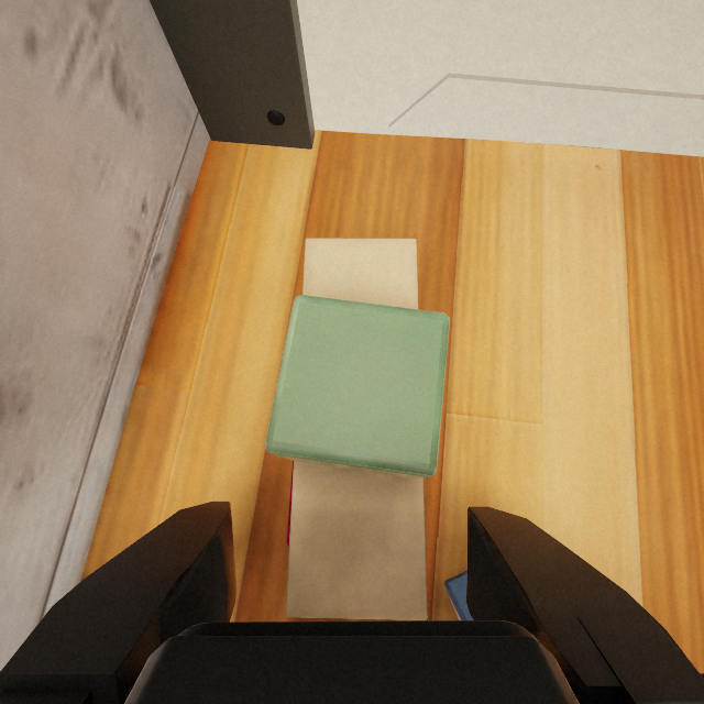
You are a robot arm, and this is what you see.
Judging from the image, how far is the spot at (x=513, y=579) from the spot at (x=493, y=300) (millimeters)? approximately 106mm
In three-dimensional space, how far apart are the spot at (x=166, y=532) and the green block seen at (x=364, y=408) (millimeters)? approximately 45mm
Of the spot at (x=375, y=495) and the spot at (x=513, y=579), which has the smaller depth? the spot at (x=513, y=579)
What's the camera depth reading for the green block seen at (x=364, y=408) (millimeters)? approximately 74mm
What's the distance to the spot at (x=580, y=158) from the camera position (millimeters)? approximately 175mm
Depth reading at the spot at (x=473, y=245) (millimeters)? approximately 165mm
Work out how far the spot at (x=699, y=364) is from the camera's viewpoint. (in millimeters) approximately 150mm
